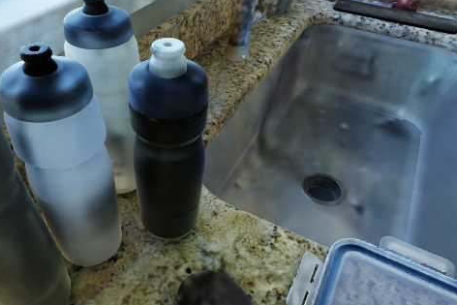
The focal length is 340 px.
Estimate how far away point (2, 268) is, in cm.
25.1
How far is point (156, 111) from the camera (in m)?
0.272
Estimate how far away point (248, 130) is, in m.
0.820
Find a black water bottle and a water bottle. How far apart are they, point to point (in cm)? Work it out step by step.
Black water bottle: pixel (169, 150), depth ≈ 30.4 cm
Water bottle: pixel (78, 160), depth ≈ 27.1 cm
Offset across the image ≈ 7.1 cm
Depth offset = 30.4 - 27.1 = 3.3 cm
Distance = √(offset across the image² + depth offset²) = √(7.1² + 3.3²) = 7.8 cm
